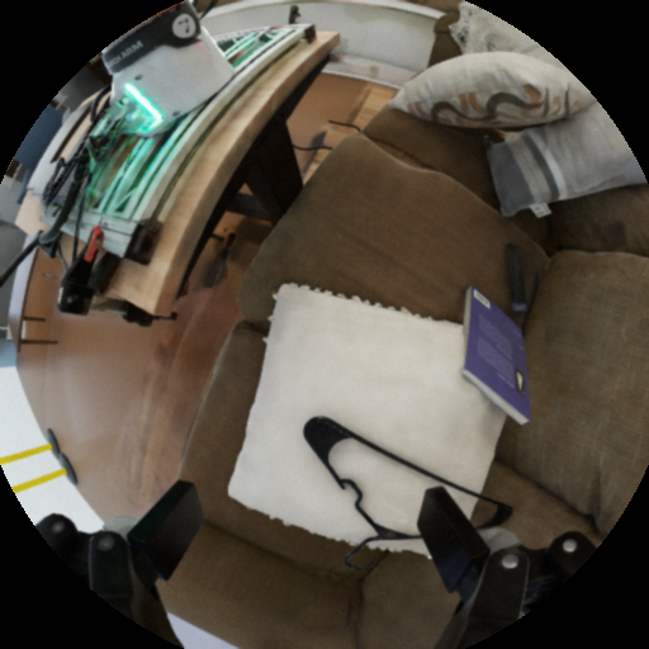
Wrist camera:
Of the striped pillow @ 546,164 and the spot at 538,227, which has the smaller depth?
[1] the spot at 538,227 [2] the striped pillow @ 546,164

[2]

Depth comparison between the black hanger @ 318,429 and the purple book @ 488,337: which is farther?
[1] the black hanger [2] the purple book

[2]

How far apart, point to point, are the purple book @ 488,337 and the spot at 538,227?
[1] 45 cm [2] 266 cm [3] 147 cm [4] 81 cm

[1]

